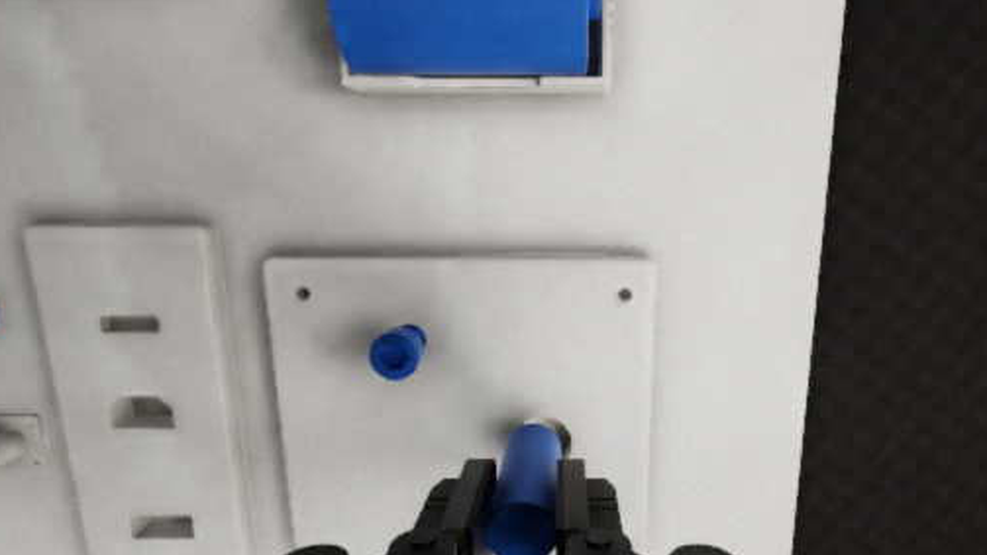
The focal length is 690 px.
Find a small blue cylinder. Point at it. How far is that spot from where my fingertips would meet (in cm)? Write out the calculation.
Where the fingertips would meet: pixel (524, 507), depth ≈ 16.5 cm
Small blue cylinder: pixel (389, 361), depth ≈ 18.3 cm
Ahead = object depth − fingertip depth = 18.3 − 16.5 = 1.8 cm
Right of the fingertips ≈ -3.7 cm
Down from the fingertips ≈ -3.5 cm
Total distance = √(ahead² + right² + down²) = √(1.8² + (-3.7)² + (-3.5)²) = 5.4 cm
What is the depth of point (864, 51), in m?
0.190
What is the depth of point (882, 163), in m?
0.197
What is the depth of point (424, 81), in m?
0.170
